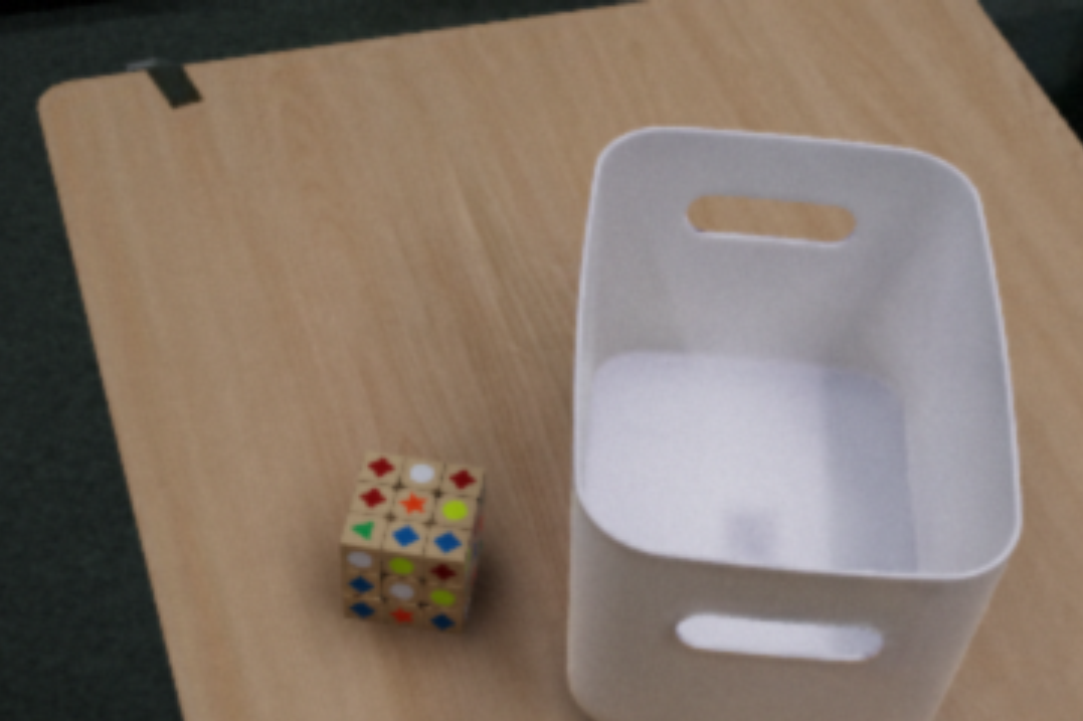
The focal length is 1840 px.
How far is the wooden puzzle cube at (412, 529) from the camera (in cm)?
86.1
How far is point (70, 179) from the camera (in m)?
1.030
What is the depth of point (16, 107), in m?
2.073
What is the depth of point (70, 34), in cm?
216.0
